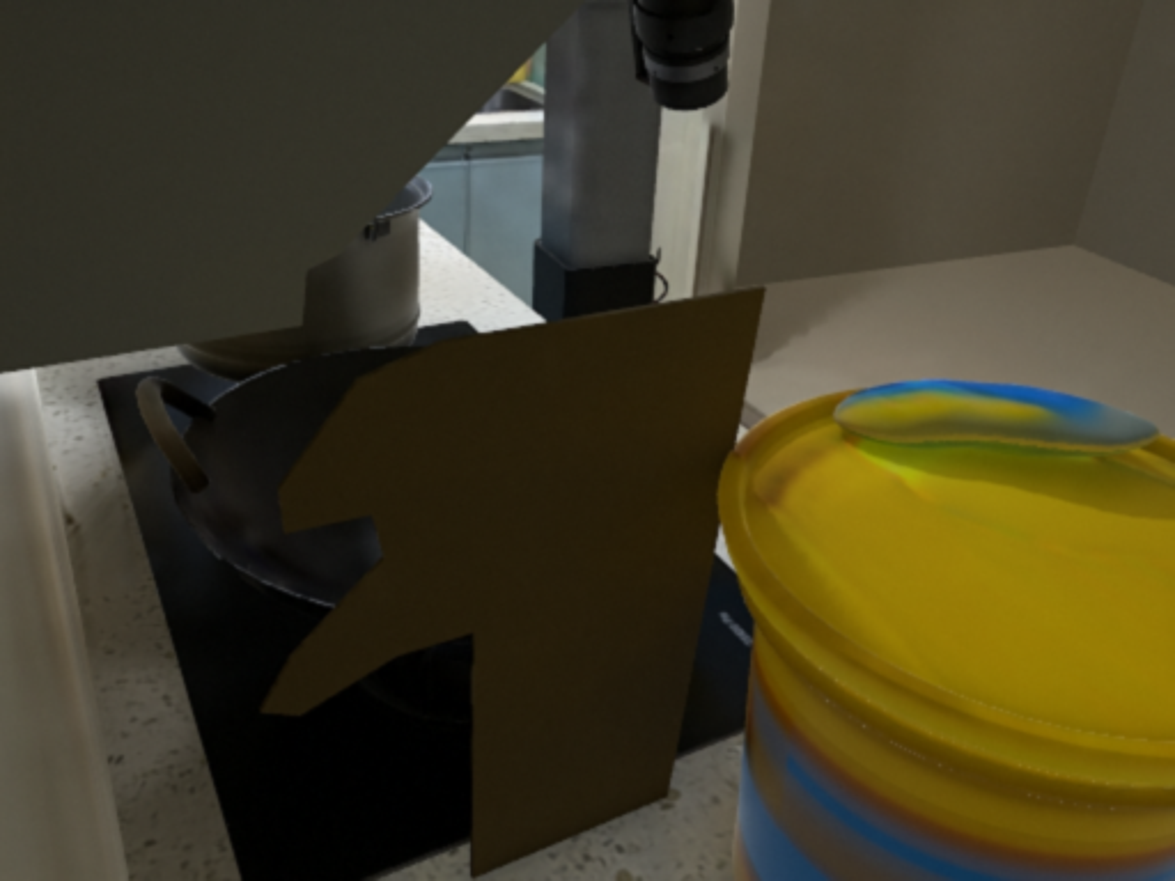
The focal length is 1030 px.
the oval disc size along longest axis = 16.1 cm
